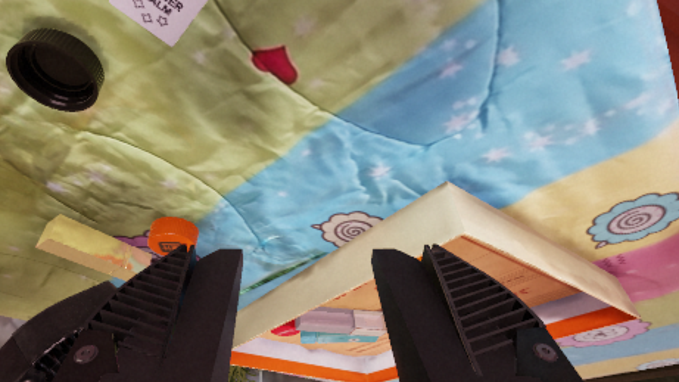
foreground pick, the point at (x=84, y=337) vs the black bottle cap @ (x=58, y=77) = The point at (x=84, y=337)
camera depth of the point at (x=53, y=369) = 14.4 centimeters
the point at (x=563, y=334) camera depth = 35.4 centimeters
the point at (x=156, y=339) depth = 9.2 centimeters
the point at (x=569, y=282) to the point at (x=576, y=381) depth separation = 15.9 centimeters
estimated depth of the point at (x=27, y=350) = 13.9 centimeters
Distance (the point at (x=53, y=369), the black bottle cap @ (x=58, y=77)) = 12.6 centimeters
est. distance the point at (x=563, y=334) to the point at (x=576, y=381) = 30.5 centimeters
